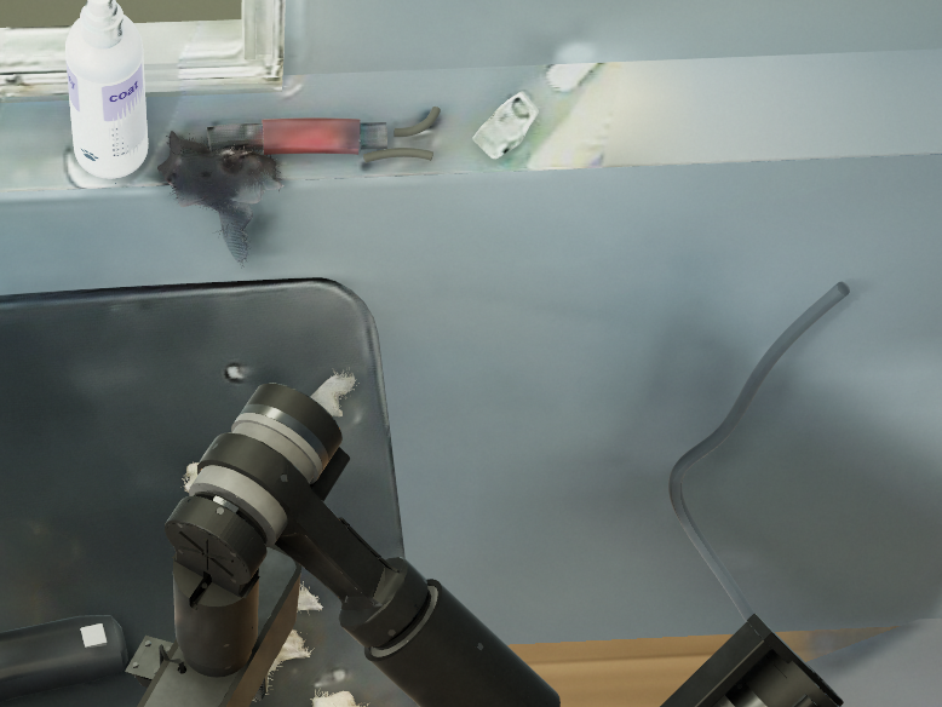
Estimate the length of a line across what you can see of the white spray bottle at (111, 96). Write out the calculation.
Physical size ≈ 4.8 cm
Opposite edges: (69, 100), (145, 94)
Size in the image = √((145 - 69)² + (100 - 94)²) = 76 px
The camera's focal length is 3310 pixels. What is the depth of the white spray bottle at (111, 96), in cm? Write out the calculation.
Depth = focal length · physical size / size in the image = 3310 · 4.8 / 76 = 209.1 cm
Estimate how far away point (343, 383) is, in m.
2.239
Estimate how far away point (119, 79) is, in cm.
205.1
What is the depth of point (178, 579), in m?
1.839
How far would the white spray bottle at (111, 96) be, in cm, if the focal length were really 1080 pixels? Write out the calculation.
Depth = focal length · physical size / size in the image = 1080 · 4.8 / 76 = 68.2 cm
